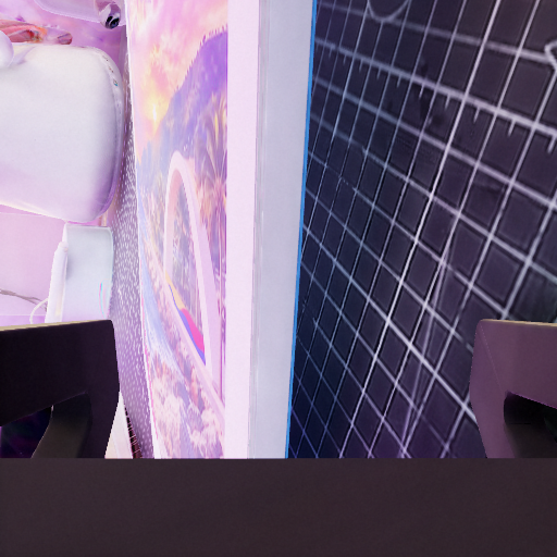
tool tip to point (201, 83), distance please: Approx. 0.069 m.
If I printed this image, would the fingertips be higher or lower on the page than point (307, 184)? Lower.
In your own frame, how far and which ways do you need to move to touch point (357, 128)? Right: 0.017 m, then up: 0.031 m, then forward: 0.066 m.
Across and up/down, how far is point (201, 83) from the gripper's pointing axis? Left: 0.020 m, then up: 0.042 m.
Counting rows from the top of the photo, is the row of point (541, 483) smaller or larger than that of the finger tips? Larger.
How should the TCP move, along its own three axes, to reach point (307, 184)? Right: 0.006 m, then up: 0.013 m, then forward: 0.088 m.
